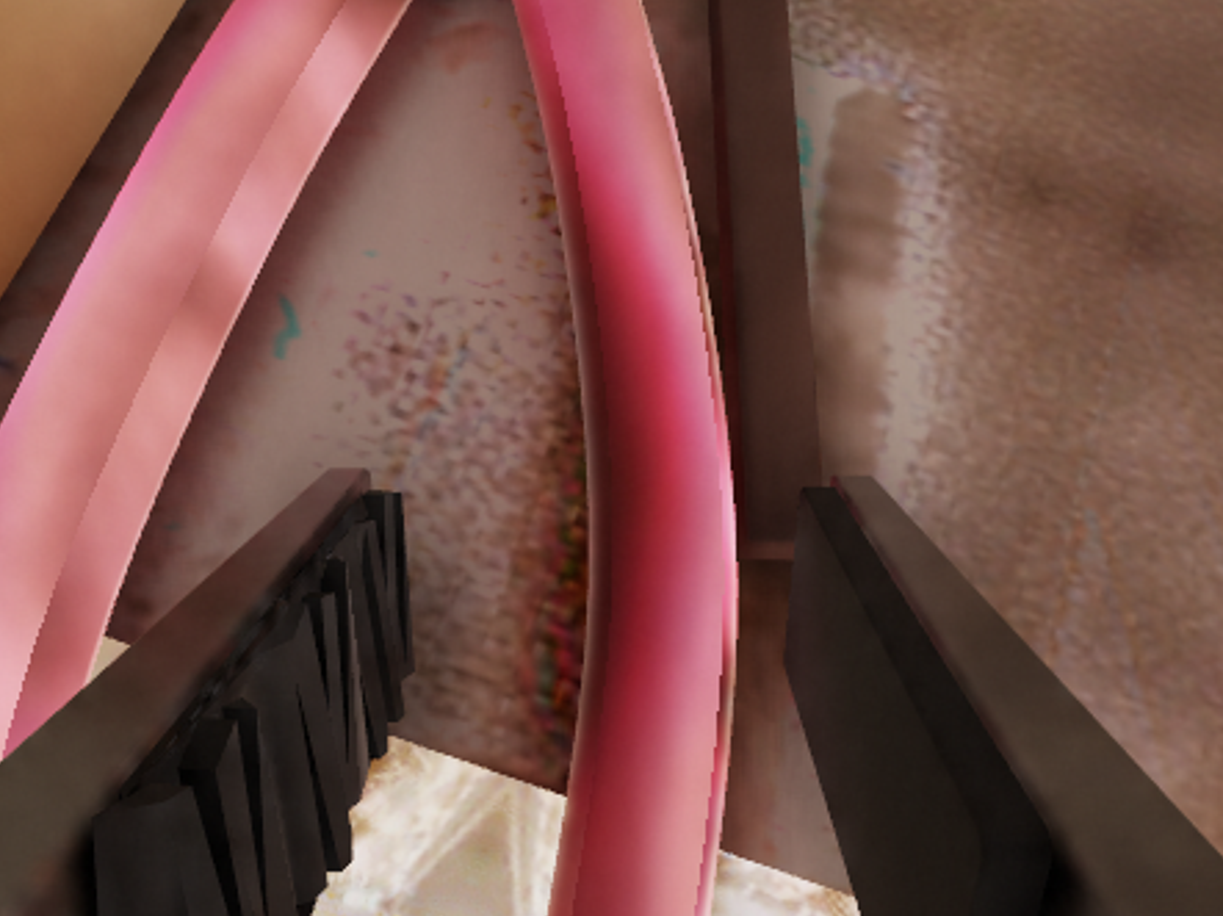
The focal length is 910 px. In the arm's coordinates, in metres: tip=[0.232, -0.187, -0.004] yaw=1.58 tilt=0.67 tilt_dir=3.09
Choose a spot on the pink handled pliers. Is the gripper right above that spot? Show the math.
Pink handled pliers: pixel (142, 327)
Spot straight below the gripper: (598, 591)
Offset right in the picture ≈ -0.048 m
Offset up in the picture ≈ 0.025 m
Picture right, in the arm's axes = (cos(yaw), sin(yaw)) = (cos(1.58), sin(1.58)) = (-0.009, 1.000)
Picture up, in the arm's axes = (-sin(yaw), cos(yaw)) = (-1.000, -0.009)
Move = offset right × picture right + offset up × picture up = -0.048 × (-0.009, 1.000) + 0.025 × (-1.000, -0.009) = (-0.025, -0.048) m
Target = tip + move = (0.232, -0.187) + (-0.025, -0.048) = (0.207, -0.235) m
Distance to move = √((-0.025)² + (-0.048)²) = 0.054 m
Lined up (within 0.02 m)? 0.054 ≥ 0.02, so no
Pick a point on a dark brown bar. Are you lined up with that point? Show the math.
Dark brown bar: pixel (756, 175)
Spot straight below the gripper: (598, 591)
Offset right in the picture ≈ 0.018 m
Offset up in the picture ≈ 0.052 m
Picture right, in the arm's axes = (cos(yaw), sin(yaw)) = (cos(1.58), sin(1.58)) = (-0.009, 1.000)
Picture up, in the arm's axes = (-sin(yaw), cos(yaw)) = (-1.000, -0.009)
Move = offset right × picture right + offset up × picture up = 0.018 × (-0.009, 1.000) + 0.052 × (-1.000, -0.009) = (-0.052, 0.018) m
Target = tip + move = (0.232, -0.187) + (-0.052, 0.018) = (0.180, -0.169) m
Distance to move = √((-0.052)² + 0.018²) = 0.055 m
Lined up (within 0.02 m)? 0.055 ≥ 0.02, so no
